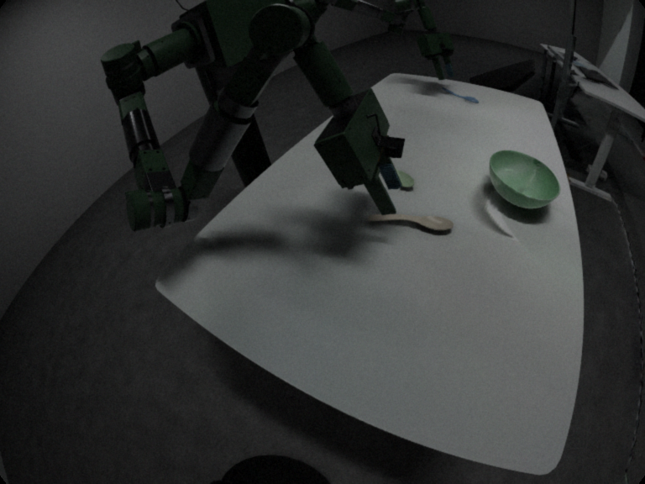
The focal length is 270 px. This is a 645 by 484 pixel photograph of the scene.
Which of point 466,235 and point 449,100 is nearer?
point 466,235

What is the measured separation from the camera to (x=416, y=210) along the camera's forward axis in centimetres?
49.0

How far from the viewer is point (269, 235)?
0.514 m

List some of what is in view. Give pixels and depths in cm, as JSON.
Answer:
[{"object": "beige spoon", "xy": [427, 220], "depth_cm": 46.0}, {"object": "light green bowl", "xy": [521, 187], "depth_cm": 47.1}]

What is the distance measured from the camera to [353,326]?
0.370m

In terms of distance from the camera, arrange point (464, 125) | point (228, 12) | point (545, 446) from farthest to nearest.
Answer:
1. point (464, 125)
2. point (228, 12)
3. point (545, 446)

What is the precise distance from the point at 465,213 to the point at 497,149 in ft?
0.918

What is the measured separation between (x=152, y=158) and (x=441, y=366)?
1.832 feet

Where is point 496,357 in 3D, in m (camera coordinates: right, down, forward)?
(0.234, 0.155, 0.295)

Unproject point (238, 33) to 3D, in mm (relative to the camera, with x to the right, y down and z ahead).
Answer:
(-222, -554, 558)

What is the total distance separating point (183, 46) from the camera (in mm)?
492

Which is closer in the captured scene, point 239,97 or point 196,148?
point 239,97

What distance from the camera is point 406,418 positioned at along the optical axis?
0.902 feet

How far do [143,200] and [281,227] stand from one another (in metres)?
0.261

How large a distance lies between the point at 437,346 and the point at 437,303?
0.066 meters

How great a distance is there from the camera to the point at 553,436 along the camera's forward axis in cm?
19.9

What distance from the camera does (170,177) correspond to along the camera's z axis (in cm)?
41.0

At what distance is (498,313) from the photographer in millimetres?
334
